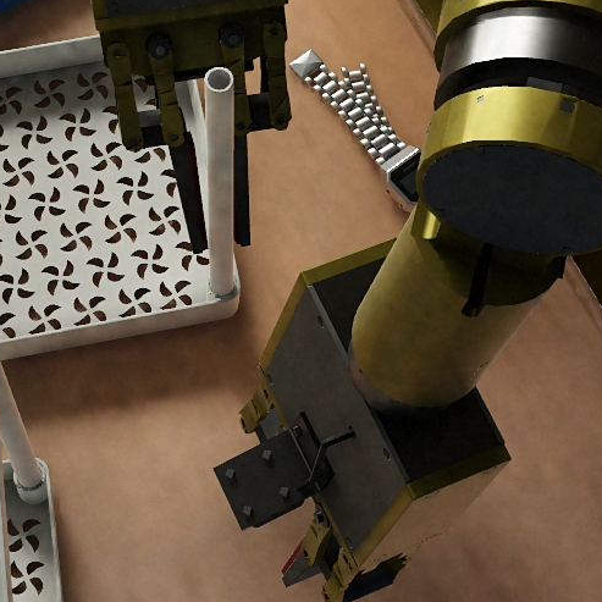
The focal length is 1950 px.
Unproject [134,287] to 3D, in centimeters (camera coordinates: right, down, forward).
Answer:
(-8.9, -0.7, 104.2)

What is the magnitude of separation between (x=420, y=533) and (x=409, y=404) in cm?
9.3

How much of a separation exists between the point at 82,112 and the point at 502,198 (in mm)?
562

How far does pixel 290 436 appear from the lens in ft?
2.467

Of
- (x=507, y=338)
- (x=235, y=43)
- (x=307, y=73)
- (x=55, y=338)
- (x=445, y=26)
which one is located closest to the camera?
(x=445, y=26)

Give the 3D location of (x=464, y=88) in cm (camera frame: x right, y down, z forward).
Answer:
(4.7, -6.1, 55.6)

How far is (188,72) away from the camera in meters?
0.930

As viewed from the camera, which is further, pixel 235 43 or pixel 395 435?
pixel 235 43

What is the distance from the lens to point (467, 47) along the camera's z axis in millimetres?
550

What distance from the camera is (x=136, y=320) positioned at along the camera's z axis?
1013mm

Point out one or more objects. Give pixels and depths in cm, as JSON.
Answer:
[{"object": "silver wristwatch", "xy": [395, 165], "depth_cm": 106.2}, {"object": "white shelf panel", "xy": [0, 73], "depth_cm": 108.1}, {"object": "white tube", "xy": [215, 108], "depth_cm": 81.9}]

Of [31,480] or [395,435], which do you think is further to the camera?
[31,480]

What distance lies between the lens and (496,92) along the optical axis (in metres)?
0.533

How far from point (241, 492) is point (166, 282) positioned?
30.9 centimetres

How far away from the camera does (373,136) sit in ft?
3.535

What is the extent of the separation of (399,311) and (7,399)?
0.296 meters

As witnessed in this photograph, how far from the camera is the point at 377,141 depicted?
3.524ft

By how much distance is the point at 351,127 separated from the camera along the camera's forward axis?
107.9 cm
